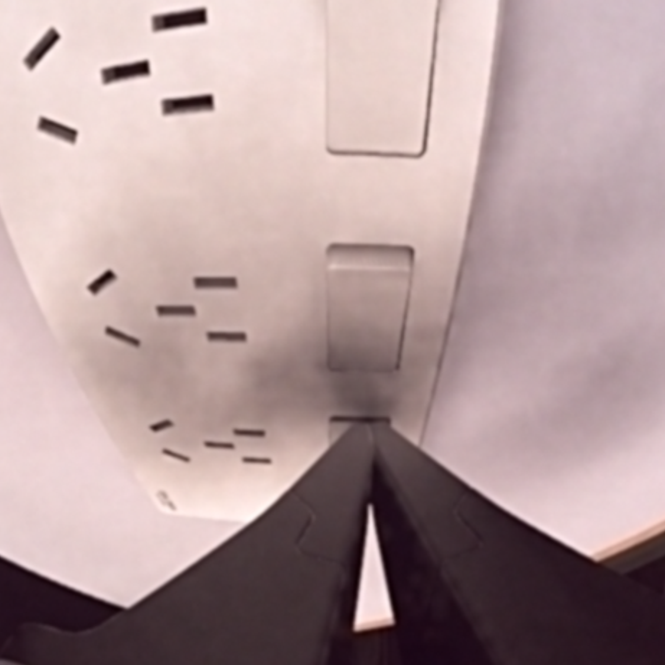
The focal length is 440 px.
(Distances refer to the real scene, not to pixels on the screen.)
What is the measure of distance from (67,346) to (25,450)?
0.137 m

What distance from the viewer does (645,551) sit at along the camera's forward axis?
1106mm

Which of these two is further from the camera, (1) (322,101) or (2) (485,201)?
(2) (485,201)

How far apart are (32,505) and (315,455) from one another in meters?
0.234

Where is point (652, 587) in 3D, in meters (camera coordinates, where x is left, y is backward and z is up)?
(-1.277, -1.226, -1.014)

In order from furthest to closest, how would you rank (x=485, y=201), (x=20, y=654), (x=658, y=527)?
(x=658, y=527) → (x=485, y=201) → (x=20, y=654)

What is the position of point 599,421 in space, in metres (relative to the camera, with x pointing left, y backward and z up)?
(-0.099, -0.141, -0.033)

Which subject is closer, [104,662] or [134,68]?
[104,662]

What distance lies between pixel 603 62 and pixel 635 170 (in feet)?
0.089

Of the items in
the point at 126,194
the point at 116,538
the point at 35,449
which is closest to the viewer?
the point at 126,194

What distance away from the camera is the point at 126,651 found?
0.084ft

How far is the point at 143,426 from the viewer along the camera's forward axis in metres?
0.107

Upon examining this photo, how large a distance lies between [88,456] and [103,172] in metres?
0.154

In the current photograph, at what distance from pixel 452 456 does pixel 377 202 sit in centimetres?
11.8

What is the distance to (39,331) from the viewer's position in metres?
0.122

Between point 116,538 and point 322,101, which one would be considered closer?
point 322,101

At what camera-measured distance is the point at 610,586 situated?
0.103 feet

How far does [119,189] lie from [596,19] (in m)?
0.094

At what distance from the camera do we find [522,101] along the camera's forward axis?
0.075 metres

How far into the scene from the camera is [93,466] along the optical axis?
0.581 feet

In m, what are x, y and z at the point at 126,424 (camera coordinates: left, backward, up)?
(0.055, -0.107, -0.024)

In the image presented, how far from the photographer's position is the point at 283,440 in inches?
4.21

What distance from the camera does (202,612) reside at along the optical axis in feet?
0.105
